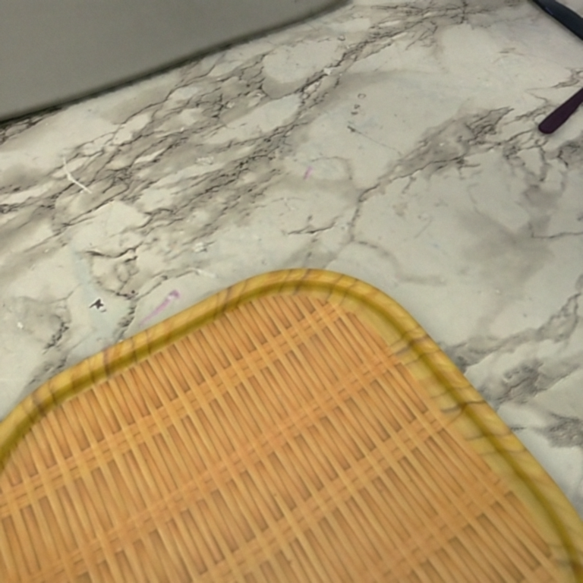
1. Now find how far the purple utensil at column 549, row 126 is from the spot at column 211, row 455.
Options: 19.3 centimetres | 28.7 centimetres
28.7 centimetres
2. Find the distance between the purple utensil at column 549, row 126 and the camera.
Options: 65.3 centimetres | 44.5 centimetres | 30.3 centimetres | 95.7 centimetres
30.3 centimetres
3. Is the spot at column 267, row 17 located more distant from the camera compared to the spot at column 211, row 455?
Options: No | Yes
Yes
